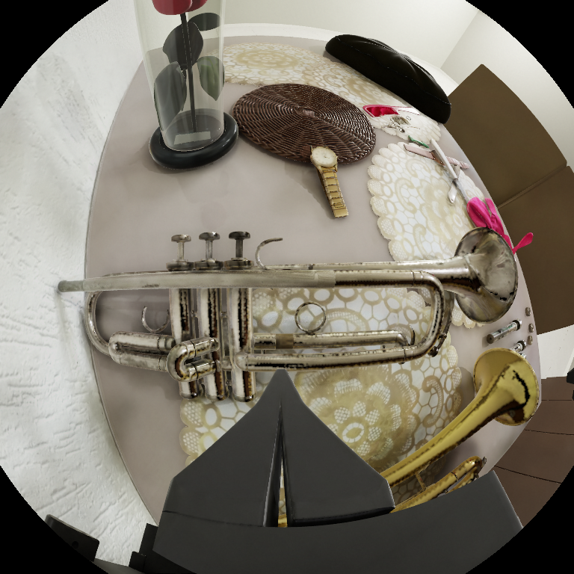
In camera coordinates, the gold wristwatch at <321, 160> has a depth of 264 millimeters.
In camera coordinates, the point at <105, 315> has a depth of 202 millimeters.
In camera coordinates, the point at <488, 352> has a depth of 216 millimeters.
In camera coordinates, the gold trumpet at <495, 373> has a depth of 192 millimeters.
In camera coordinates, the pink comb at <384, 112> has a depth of 369 millimeters.
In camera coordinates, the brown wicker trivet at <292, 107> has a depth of 316 millimeters.
